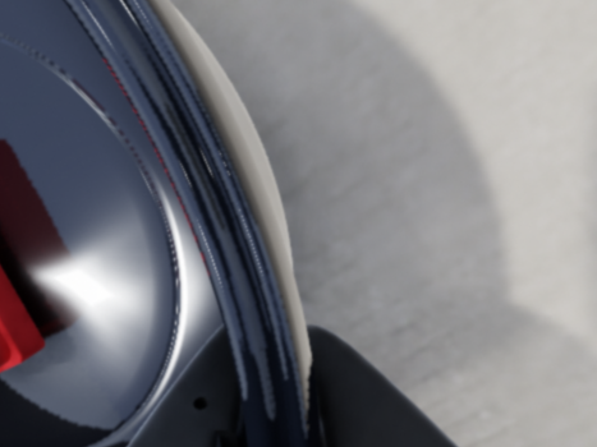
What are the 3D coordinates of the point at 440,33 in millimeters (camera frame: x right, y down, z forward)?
(25, -34, 99)

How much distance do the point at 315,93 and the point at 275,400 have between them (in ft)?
0.24

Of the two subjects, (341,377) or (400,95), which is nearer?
(341,377)

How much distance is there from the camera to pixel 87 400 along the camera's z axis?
0.337 feet

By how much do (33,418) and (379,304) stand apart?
0.07 meters

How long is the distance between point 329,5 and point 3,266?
74 millimetres

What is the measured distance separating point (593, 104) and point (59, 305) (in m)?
0.10

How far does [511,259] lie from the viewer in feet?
0.35

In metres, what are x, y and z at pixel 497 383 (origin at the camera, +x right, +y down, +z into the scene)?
(0.041, 0.033, 0.115)

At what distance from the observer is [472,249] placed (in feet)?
0.36

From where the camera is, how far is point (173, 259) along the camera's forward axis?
3.58 inches

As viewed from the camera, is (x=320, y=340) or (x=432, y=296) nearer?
(x=320, y=340)

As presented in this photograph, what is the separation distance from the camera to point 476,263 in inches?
4.29

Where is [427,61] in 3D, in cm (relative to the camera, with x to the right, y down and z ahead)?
(2.3, -2.9, 10.1)

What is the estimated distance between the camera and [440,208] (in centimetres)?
10.8

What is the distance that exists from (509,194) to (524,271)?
0.60 inches

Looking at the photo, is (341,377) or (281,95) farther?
(281,95)

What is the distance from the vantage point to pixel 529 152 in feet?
0.33

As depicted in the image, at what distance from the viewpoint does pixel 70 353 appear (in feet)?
0.33

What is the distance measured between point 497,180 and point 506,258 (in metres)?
0.01

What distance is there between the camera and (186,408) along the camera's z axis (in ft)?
0.18
